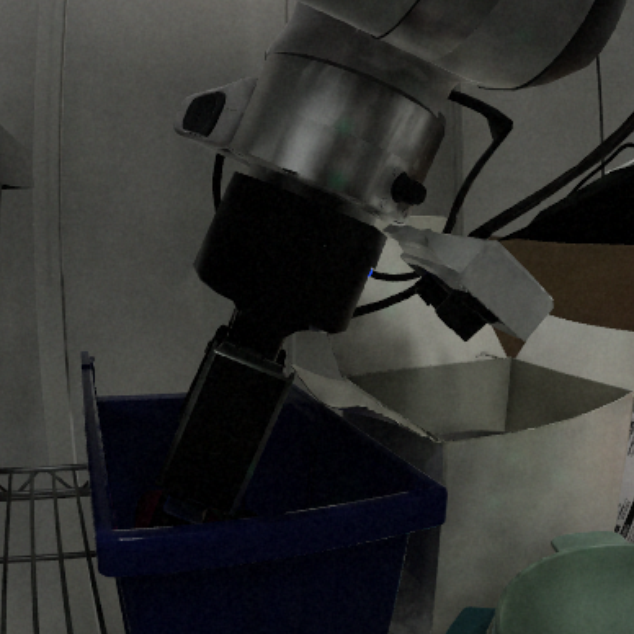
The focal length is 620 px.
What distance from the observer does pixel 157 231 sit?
110.9 centimetres

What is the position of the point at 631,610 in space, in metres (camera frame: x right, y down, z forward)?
(0.159, 0.152, 0.265)

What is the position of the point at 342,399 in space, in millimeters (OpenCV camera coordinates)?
(14, 44, 328)

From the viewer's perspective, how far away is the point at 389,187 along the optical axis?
0.789 ft

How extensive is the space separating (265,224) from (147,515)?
0.168 metres

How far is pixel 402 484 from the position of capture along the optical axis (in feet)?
0.824

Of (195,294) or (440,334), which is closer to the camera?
(440,334)

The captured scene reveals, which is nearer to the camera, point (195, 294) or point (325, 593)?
point (325, 593)

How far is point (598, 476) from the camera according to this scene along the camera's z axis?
12.58 inches

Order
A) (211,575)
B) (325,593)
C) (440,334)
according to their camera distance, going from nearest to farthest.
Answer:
(211,575) < (325,593) < (440,334)

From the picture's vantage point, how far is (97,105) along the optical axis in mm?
1017

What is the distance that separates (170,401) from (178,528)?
1.121 ft

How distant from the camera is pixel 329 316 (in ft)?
0.842

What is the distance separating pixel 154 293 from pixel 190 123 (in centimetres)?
87.2

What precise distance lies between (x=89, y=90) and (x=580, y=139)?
0.914 meters

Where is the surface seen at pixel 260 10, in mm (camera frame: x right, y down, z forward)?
(-108, -605, 1120)

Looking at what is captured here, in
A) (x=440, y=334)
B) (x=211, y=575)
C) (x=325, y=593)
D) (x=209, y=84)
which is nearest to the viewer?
(x=211, y=575)

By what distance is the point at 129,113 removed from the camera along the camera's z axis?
1.046 m

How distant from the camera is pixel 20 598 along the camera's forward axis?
1.096 m

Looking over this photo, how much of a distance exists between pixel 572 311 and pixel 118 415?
0.391 metres

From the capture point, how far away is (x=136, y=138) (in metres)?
1.060

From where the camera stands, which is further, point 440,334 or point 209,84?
point 209,84

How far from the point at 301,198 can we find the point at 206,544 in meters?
0.133
